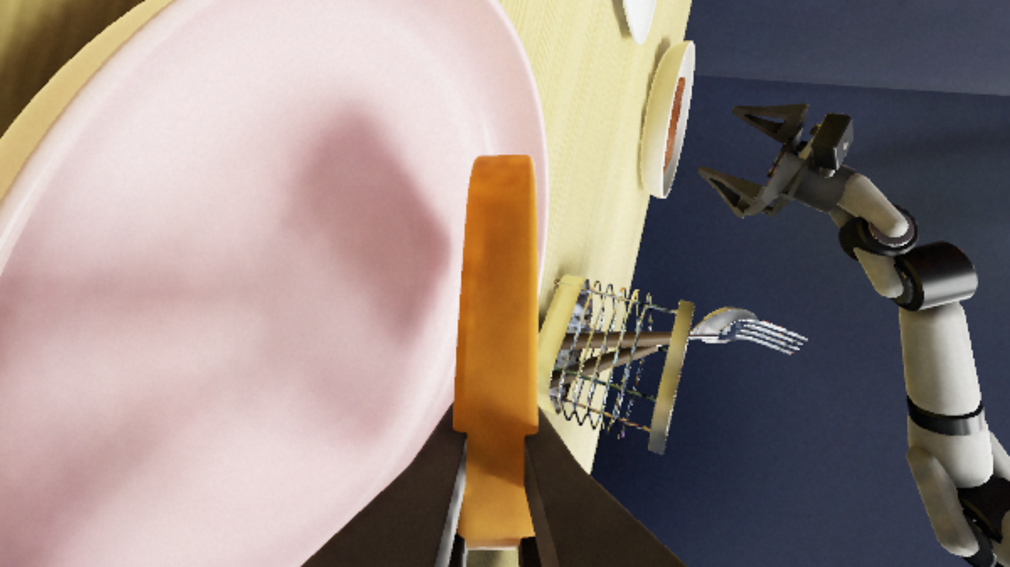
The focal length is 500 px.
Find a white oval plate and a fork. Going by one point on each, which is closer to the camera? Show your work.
White oval plate: pixel (653, 157), depth: about 58.9 cm
Fork: pixel (726, 333), depth: about 38.7 cm
Comparison: 38.7 < 58.9
Closer to the camera: fork
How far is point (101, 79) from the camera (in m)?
0.061
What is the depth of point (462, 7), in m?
0.149
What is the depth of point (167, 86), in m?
0.095
